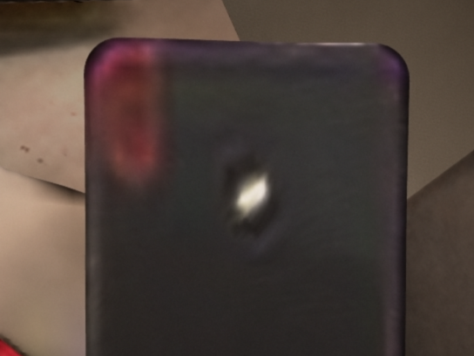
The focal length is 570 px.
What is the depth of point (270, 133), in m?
0.14
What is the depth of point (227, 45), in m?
0.14
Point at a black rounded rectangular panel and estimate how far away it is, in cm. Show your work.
Position in the image: (288, 228)
Endpoints: (85, 277), (405, 277)
Span in the image = 405 − 85 = 320 px
Real span ≈ 8.1 cm
Depth = focal length × real span ÷ span in the image = 570 × 8.1 ÷ 320 = 14.4 cm
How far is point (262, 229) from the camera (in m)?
0.14
